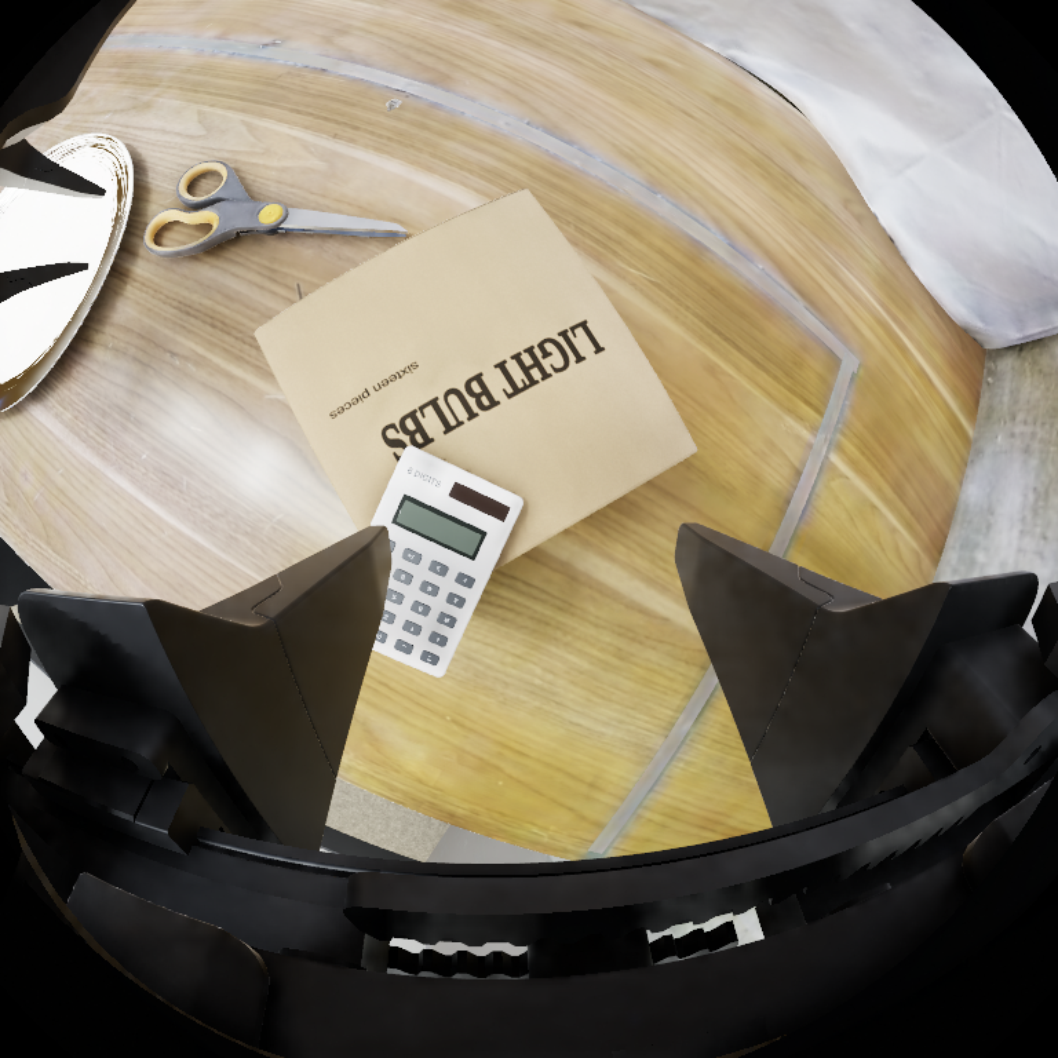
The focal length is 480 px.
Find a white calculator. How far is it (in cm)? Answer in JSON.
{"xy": [449, 558], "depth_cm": 19.7}
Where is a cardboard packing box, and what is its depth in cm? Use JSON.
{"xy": [564, 398], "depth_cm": 20.5}
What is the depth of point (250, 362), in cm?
25.8
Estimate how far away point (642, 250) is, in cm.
29.5
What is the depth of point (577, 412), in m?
0.206
